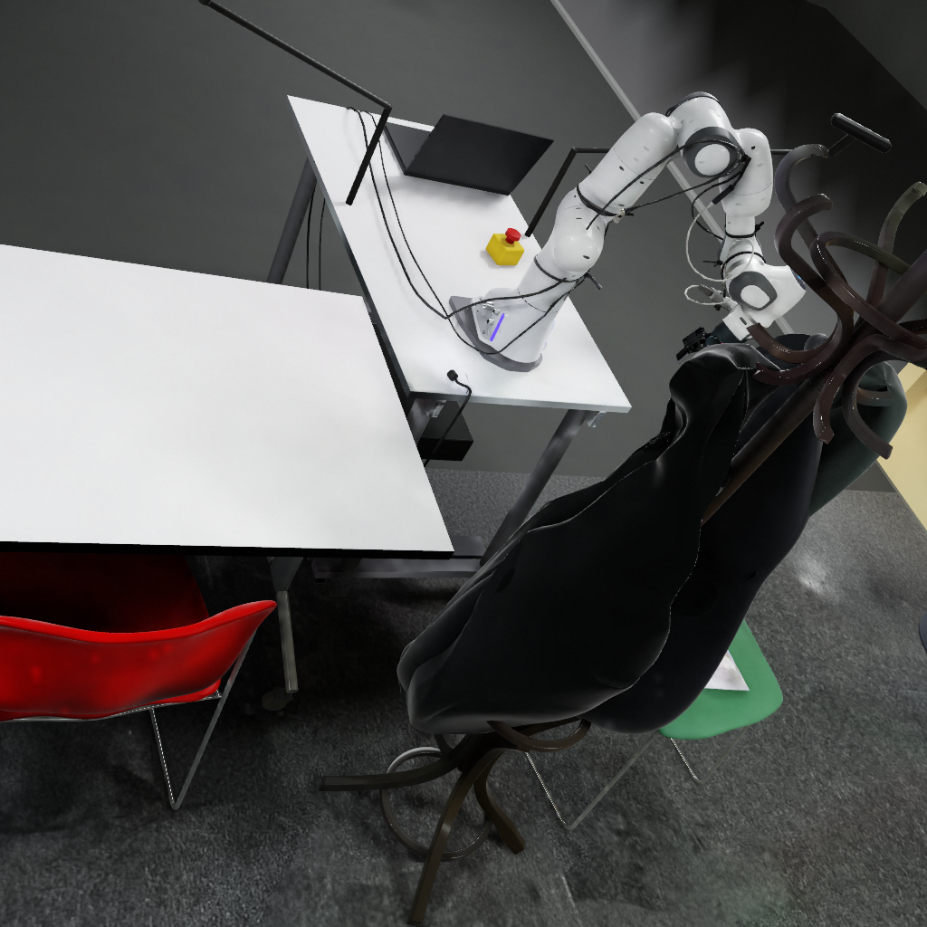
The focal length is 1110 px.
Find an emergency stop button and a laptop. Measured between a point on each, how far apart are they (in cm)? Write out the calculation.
Emergency stop button: pixel (502, 250), depth ≈ 287.7 cm
Laptop: pixel (508, 156), depth ≈ 303.4 cm
Gap in the image plane ≈ 28.7 cm
Depth gap = 303.4 - 287.7 = 15.7 cm
Total distance = sqrt(gap in the image plane^2 + depth gap^2) = sqrt(28.7^2 + 15.7^2) = 32.7 cm
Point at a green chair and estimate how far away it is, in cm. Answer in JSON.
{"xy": [707, 707], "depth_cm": 255.8}
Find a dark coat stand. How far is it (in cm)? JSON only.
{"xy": [817, 389], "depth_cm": 167.6}
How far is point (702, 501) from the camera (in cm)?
168.1
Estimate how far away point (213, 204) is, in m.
3.898
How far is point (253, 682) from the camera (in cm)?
263.5
